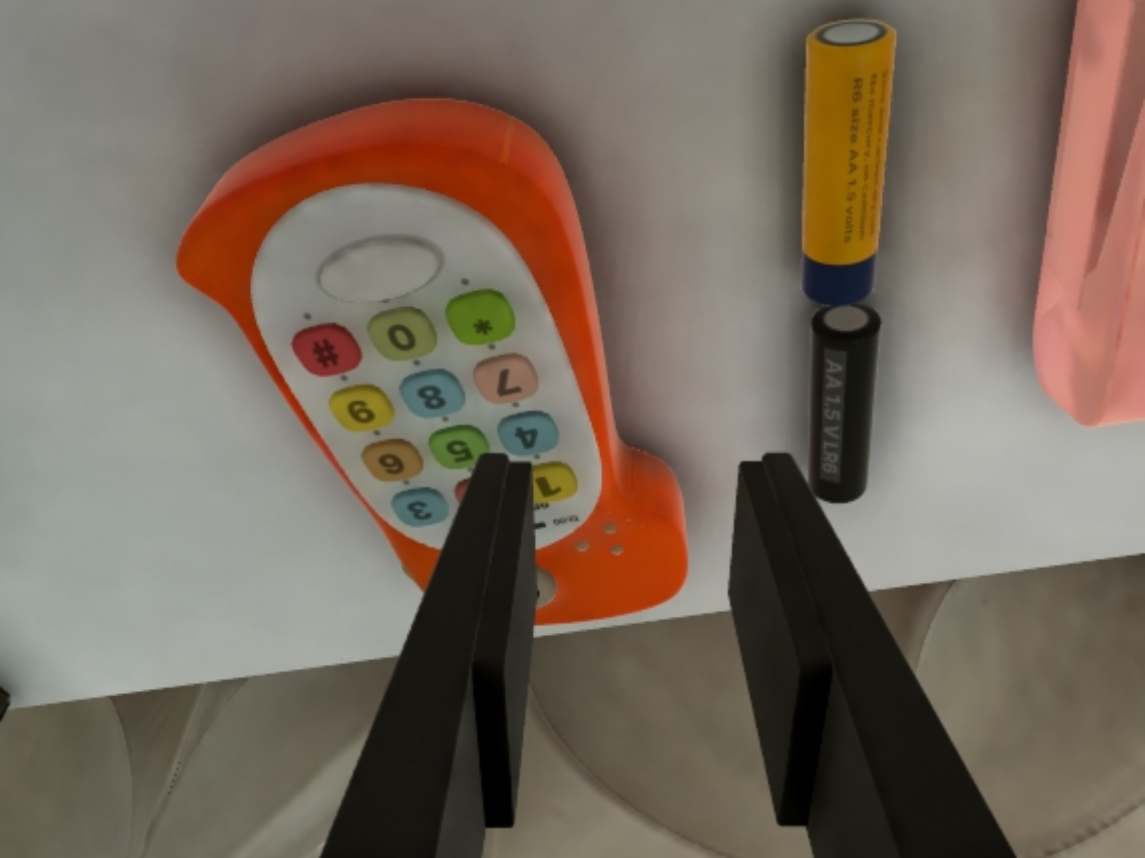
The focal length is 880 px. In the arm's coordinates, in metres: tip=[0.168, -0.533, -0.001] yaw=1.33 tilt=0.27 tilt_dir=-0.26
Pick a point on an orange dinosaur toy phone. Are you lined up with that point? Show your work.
Orange dinosaur toy phone: at (375, 273)
Going straight down, the gripper lands at: (624, 246)
Gap right in the image ≈ -0.044 m
Gap up in the image ≈ 0.010 m, after correcting for the viewing angle (in raw pixels, the point is below the landing spot)
Image right, in the arm's axes = (cos(yaw), sin(yaw)) = (cos(1.33), sin(1.33)) = (0.238, 0.971)
Image up, in the arm's axes = (-sin(yaw), cos(yaw)) = (-0.971, 0.238)
Move = gap right × image right + gap up × image up = -0.044 × (0.238, 0.971) + 0.010 × (-0.971, 0.238) = (-0.020, -0.040) m
New position = tip + move = (0.168, -0.533) + (-0.020, -0.040) = (0.148, -0.573) m
Length of the move = √((-0.020)² + (-0.040)²) = 0.045 m
Lined up (within 0.02 m)? 0.045 ≥ 0.02, so no
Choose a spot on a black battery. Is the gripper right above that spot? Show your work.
Black battery: at (849, 381)
Going straight down, the gripper lands at: (624, 246)
Gap right in the image ≈ 0.047 m
Gap up in the image ≈ -0.023 m
Image right, in the arm's axes = (cos(yaw), sin(yaw)) = (cos(1.33), sin(1.33)) = (0.238, 0.971)
Image up, in the arm's axes = (-sin(yaw), cos(yaw)) = (-0.971, 0.238)
Move = gap right × image right + gap up × image up = 0.047 × (0.238, 0.971) + (-0.023) × (-0.971, 0.238) = (0.034, 0.040) m
New position = tip + move = (0.168, -0.533) + (0.034, 0.040) = (0.202, -0.493) m
Length of the move = √(0.034² + 0.040²) = 0.052 m
Lined up (within 0.02 m)? 0.052 ≥ 0.02, so no
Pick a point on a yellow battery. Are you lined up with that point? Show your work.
Yellow battery: at (829, 269)
Going straight down, the gripper lands at: (624, 246)
Gap right in the image ≈ 0.038 m
Gap up in the image ≈ 0.003 m
Image right, in the arm's axes = (cos(yaw), sin(yaw)) = (cos(1.33), sin(1.33)) = (0.238, 0.971)
Image up, in the arm's axes = (-sin(yaw), cos(yaw)) = (-0.971, 0.238)
Move = gap right × image right + gap up × image up = 0.038 × (0.238, 0.971) + 0.003 × (-0.971, 0.238) = (0.006, 0.038) m
New position = tip + move = (0.168, -0.533) + (0.006, 0.038) = (0.174, -0.495) m
Length of the move = √(0.006² + 0.038²) = 0.038 m
Lined up (within 0.02 m)? 0.038 ≥ 0.02, so no
